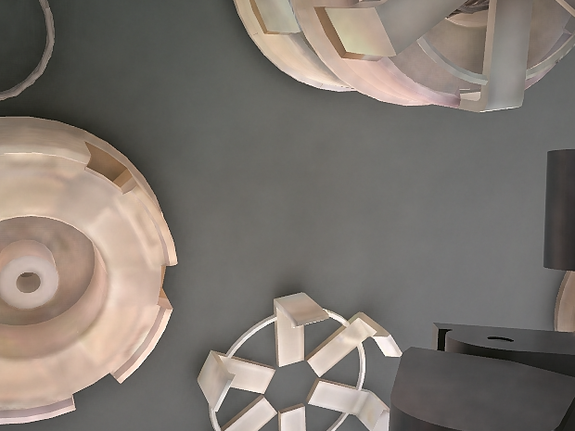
(1) Order point [396, 411] and point [281, 57] by distance to the camera: which is closest?
Solution: point [396, 411]
(2) Order point [571, 317] and point [65, 366] by distance to the camera: which is closest?
Solution: point [65, 366]
(3) What's the depth of point [62, 254] in this frame?
Solution: 139 millimeters
